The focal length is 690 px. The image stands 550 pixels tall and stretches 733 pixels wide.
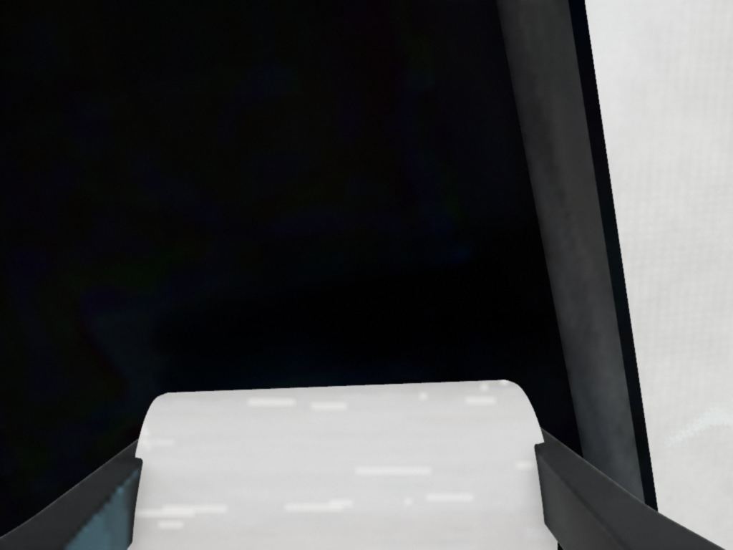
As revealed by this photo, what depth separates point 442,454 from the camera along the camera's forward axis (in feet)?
0.324

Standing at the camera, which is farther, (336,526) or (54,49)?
(54,49)

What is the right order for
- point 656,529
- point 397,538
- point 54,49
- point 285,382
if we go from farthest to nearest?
point 285,382 > point 54,49 > point 397,538 > point 656,529

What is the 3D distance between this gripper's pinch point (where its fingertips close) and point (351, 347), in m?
0.031

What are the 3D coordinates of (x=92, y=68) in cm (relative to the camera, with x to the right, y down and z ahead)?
(-4.7, -3.6, 11.9)

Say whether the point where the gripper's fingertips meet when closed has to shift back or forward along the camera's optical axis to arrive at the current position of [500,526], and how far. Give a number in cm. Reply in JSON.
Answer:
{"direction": "back", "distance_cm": 1.9}

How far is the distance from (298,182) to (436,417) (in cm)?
5.2

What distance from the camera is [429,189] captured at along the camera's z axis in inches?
5.14

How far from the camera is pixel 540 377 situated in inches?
5.83

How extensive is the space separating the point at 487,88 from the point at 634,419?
6.2 cm

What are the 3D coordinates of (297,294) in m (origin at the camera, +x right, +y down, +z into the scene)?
(-0.014, 0.004, 0.137)

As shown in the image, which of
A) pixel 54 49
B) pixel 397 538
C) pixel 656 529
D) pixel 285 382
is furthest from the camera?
pixel 285 382

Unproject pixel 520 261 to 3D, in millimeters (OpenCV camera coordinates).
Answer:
(31, -3, 137)

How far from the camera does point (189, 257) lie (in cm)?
13.3

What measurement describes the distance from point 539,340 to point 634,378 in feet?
0.129

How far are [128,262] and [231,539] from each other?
6.1cm

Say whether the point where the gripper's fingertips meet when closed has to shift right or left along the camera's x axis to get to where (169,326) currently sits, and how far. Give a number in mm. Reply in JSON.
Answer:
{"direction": "left", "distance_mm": 36}

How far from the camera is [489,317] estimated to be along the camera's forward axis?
0.142 metres

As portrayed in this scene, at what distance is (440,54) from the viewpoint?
12.2cm

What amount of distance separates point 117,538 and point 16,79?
79mm

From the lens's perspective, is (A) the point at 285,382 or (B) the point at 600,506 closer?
(B) the point at 600,506

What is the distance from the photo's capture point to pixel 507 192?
0.433ft

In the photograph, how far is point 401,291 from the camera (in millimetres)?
138

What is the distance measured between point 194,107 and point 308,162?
0.074 feet

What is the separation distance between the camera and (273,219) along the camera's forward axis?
0.131 meters

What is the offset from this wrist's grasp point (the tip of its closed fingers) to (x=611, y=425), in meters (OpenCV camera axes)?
(0.048, -0.003, 0.008)

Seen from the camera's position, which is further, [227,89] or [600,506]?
[227,89]
